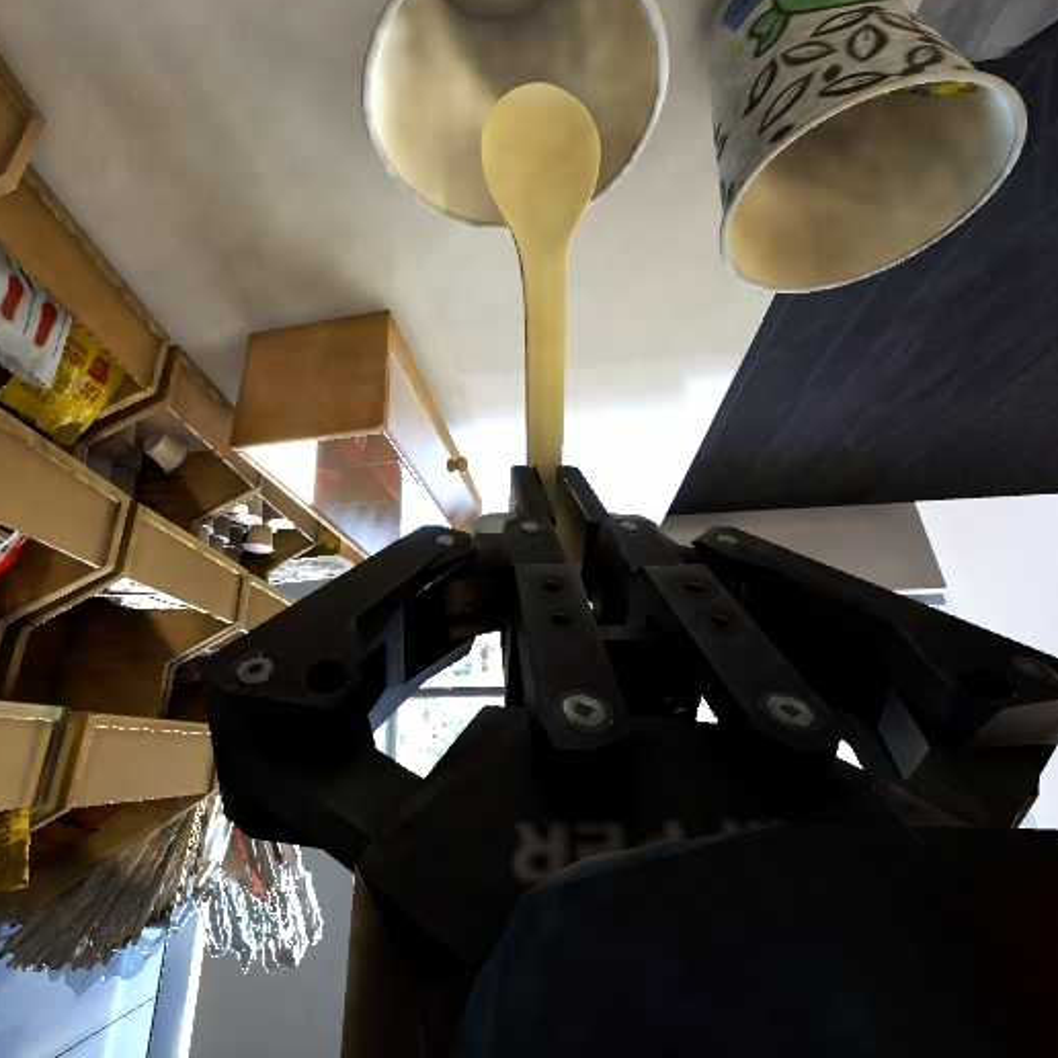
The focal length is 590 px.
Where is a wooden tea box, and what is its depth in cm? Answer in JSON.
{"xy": [363, 439], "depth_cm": 39.1}
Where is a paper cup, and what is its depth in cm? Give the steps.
Pixel: (936, 173)
Opposite edges: (703, 38), (940, 237)
Size in the image = √((940 - 703)² + (237 - 38)²) = 309 px
Physical size ≈ 12.4 cm
Distance from the camera = focal length · physical size / size in the image = 590 · 12.4 / 309 = 23.7 cm
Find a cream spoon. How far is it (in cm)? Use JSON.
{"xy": [523, 138], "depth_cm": 18.4}
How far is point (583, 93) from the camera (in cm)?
21.5
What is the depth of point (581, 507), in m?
0.141
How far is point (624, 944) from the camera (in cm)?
3.6
